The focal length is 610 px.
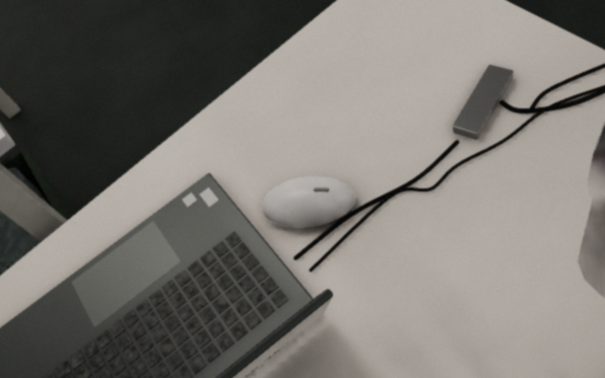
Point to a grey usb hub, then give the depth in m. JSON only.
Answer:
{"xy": [475, 111], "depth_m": 0.684}

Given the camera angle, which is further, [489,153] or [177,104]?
[177,104]

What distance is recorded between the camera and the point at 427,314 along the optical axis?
1.923 feet

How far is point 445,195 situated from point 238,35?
5.041ft

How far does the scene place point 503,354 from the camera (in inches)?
21.57

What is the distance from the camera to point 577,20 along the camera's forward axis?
1698 millimetres

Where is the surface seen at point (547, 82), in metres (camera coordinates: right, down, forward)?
(0.281, -0.122, 0.695)

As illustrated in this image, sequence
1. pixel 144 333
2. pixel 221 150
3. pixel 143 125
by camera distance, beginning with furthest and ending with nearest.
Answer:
pixel 143 125 > pixel 221 150 > pixel 144 333

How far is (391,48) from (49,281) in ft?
1.69

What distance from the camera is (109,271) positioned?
69.7 cm

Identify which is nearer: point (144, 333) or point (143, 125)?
point (144, 333)

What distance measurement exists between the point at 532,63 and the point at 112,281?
1.804ft

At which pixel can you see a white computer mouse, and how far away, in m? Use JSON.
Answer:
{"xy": [287, 206], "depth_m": 0.661}

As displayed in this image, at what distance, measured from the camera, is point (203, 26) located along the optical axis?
6.966 ft

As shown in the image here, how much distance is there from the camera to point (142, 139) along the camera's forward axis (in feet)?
6.24

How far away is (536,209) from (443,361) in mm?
184

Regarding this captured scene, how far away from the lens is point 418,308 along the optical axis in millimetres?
592

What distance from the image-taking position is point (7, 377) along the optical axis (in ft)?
2.16

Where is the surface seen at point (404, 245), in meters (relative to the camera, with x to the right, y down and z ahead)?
(0.106, 0.059, 0.632)
